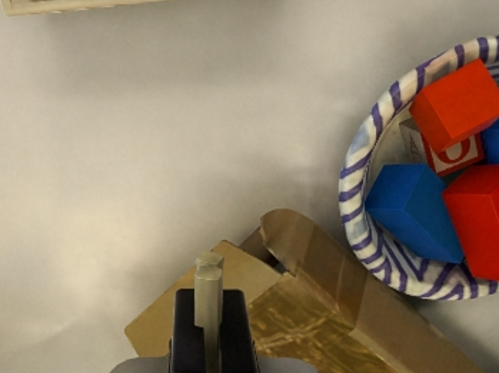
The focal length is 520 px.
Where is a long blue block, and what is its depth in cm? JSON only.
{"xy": [432, 229], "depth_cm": 28.5}
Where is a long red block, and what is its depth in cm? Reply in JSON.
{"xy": [491, 219], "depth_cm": 26.8}
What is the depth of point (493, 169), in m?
0.28
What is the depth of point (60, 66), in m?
0.29
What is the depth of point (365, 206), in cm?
29.7
